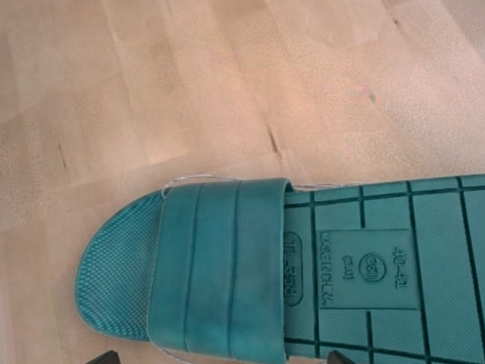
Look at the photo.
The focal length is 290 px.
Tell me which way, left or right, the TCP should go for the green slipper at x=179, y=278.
left
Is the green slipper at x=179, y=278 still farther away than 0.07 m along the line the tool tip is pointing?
no
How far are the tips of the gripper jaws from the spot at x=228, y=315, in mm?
~39 mm
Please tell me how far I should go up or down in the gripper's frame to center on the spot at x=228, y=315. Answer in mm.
down: 20 mm
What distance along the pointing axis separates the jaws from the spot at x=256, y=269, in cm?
~4.4 cm
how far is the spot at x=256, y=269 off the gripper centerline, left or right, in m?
right: 0.014 m
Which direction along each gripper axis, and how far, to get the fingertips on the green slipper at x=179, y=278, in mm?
left: 26 mm / down: 13 mm / forward: 50 mm
